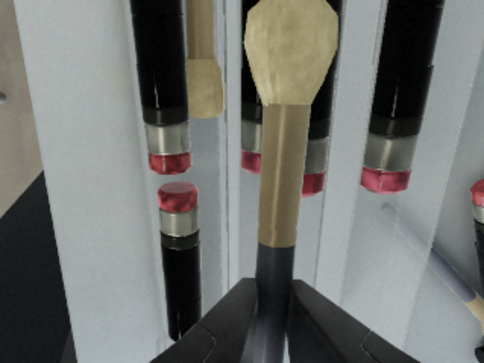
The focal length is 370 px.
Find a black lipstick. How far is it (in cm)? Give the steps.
Pixel: (157, 5)
Endpoints: (130, 10), (181, 7)
Size in pixels = sqrt((181 - 130)**2 + (10 - 7)**2) = 51 px
True size ~ 1.7 cm
Depth = focal length * true size / size in pixels = 370 * 1.7 / 51 = 12.3 cm
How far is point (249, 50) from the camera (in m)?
0.080
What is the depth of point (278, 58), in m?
0.076
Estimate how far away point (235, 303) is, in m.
0.086
